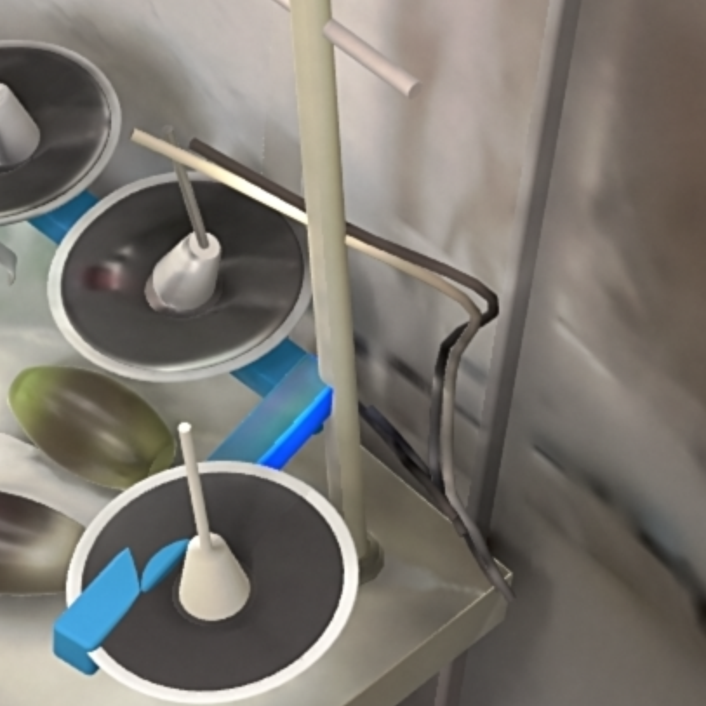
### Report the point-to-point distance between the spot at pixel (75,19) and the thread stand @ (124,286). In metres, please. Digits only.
0.25

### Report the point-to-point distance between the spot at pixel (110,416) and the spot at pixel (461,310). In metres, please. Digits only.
0.17

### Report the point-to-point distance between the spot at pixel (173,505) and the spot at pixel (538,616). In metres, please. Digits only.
0.34

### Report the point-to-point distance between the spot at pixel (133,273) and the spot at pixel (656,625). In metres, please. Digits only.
0.32

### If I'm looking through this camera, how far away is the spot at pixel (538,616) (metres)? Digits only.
1.64

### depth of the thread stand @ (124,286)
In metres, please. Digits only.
1.46

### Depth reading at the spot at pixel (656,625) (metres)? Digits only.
1.56

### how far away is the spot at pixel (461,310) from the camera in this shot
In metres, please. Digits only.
1.51

